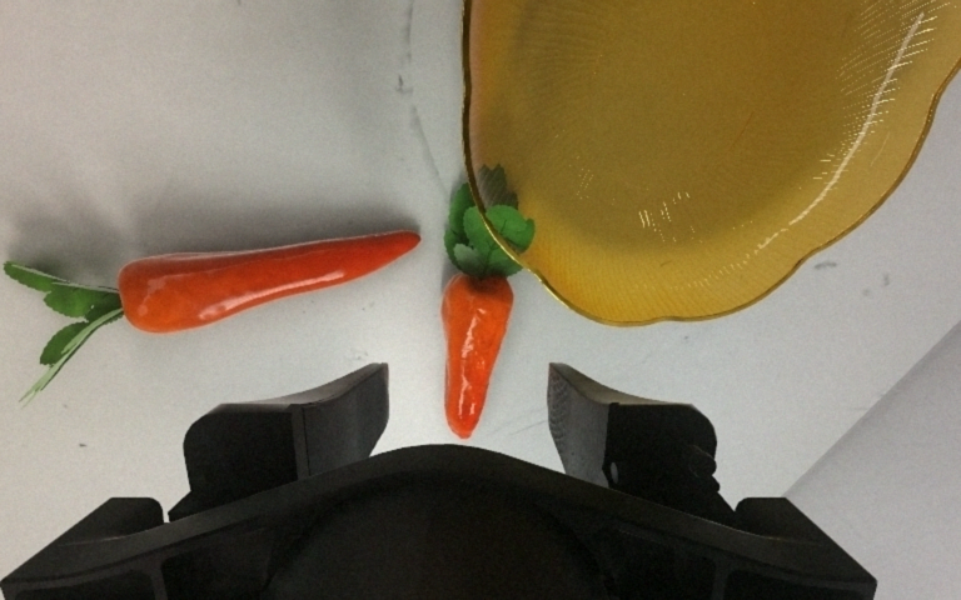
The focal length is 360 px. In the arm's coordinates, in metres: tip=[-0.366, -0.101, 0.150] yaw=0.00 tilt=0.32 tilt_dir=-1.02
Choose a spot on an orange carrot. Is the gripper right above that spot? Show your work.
Orange carrot: at (478, 281)
Going straight down, the gripper lands at: (452, 318)
Gap right in the image ≈ 0.017 m
Gap up in the image ≈ 0.014 m
Image right, in the arm's axes = (cos(yaw), sin(yaw)) = (cos(0.00), sin(0.00)) = (1.000, 0.000)
Image up, in the arm's axes = (-sin(yaw), cos(yaw)) = (0.000, 1.000)
Move = gap right × image right + gap up × image up = 0.017 × (1.000, 0.000) + 0.014 × (0.000, 1.000) = (0.017, 0.014) m
New position = tip + move = (-0.366, -0.101) + (0.017, 0.014) = (-0.349, -0.087) m
Length of the move = √(0.017² + 0.014²) = 0.022 m
Lined up (within 0.02 m)? 0.022 ≥ 0.02, so no
